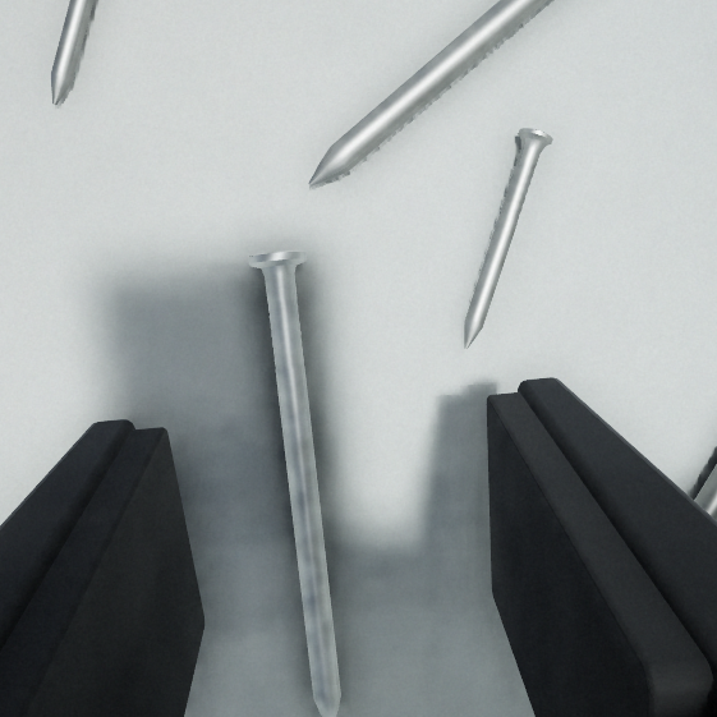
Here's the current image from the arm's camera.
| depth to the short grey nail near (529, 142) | 89 mm. |
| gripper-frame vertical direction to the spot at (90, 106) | Up. |
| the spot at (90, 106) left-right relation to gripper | Left. |
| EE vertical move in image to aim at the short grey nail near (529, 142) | Up. |
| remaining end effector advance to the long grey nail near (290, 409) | 16 mm. |
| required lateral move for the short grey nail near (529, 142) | Right. |
